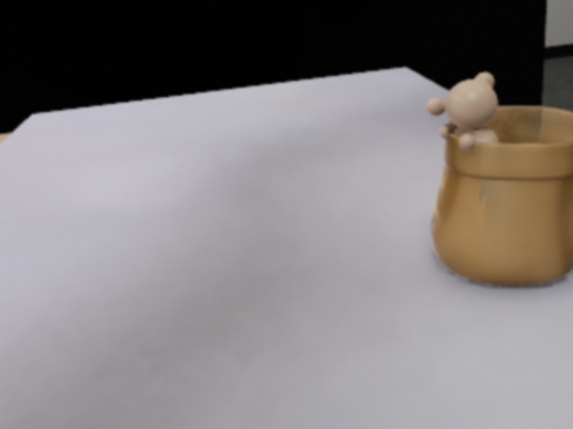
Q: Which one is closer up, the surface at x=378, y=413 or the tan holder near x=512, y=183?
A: The surface at x=378, y=413 is closer.
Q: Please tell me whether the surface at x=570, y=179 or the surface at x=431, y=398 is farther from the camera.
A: The surface at x=570, y=179, by depth.
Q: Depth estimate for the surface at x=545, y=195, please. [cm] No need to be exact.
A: Close to 27 centimetres.
